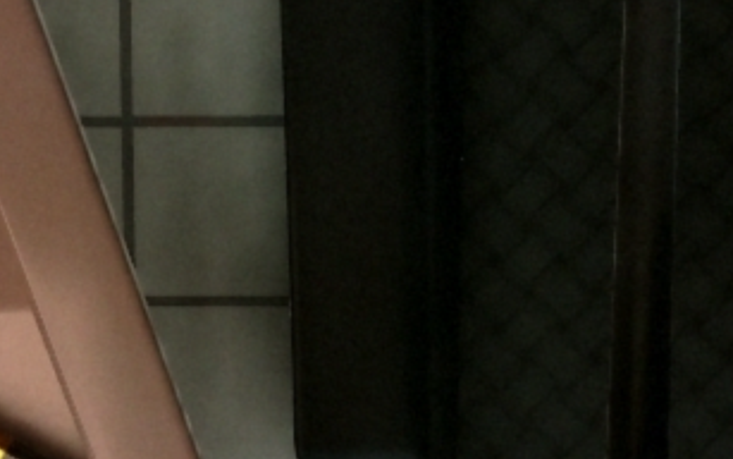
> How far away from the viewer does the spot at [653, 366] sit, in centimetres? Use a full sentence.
The spot at [653, 366] appears at a camera distance of 11.2 cm.
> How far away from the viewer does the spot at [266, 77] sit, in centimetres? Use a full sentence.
The spot at [266, 77] appears at a camera distance of 21.2 cm.
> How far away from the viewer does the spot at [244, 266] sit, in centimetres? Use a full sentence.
The spot at [244, 266] appears at a camera distance of 21.6 cm.
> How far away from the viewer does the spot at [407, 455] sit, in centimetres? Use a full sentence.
The spot at [407, 455] appears at a camera distance of 19.2 cm.
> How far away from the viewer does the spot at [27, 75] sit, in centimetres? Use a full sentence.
The spot at [27, 75] appears at a camera distance of 12.3 cm.
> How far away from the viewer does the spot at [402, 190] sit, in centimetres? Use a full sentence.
The spot at [402, 190] appears at a camera distance of 18.6 cm.
